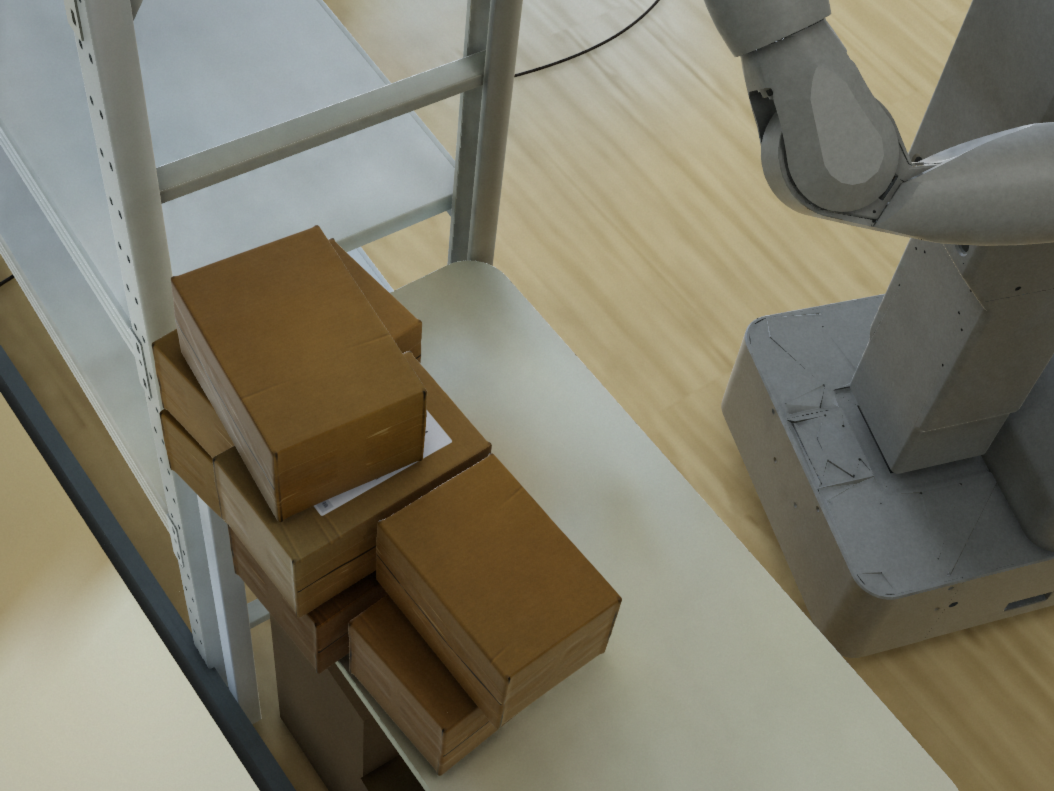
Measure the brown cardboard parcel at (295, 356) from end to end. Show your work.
Actual size ~ 21.6 cm
Endpoints: (237, 254), (367, 482)
Size in pixels = sqrt((367 - 237)**2 + (482 - 254)**2) = 262 px
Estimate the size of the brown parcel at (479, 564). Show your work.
Actual size ~ 19.3 cm
Endpoints: (424, 495), (568, 676)
Size in pixels = sqrt((568 - 424)**2 + (676 - 495)**2) = 231 px
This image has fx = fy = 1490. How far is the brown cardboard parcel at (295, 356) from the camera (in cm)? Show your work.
Depth = focal length * actual size / size in pixels = 1490 * 21.6 / 262 = 122.8 cm
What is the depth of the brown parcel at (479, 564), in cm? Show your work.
Depth = focal length * actual size / size in pixels = 1490 * 19.3 / 231 = 124.5 cm
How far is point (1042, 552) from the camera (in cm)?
211.3
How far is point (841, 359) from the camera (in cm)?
226.7
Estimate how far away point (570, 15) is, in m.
3.019
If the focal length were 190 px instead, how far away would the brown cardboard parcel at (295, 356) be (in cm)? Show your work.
Depth = focal length * actual size / size in pixels = 190 * 21.6 / 262 = 15.7 cm
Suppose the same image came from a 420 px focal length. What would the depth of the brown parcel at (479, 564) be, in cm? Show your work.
Depth = focal length * actual size / size in pixels = 420 * 19.3 / 231 = 35.1 cm
